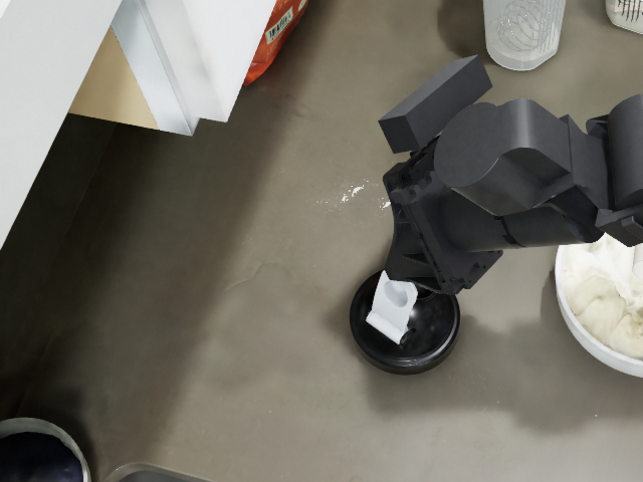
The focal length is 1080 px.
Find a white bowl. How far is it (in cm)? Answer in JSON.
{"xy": [587, 338], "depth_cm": 84.8}
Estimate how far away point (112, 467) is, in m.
0.920
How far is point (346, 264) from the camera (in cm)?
98.4
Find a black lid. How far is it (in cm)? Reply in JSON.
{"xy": [431, 329], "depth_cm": 90.7}
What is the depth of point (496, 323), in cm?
93.6
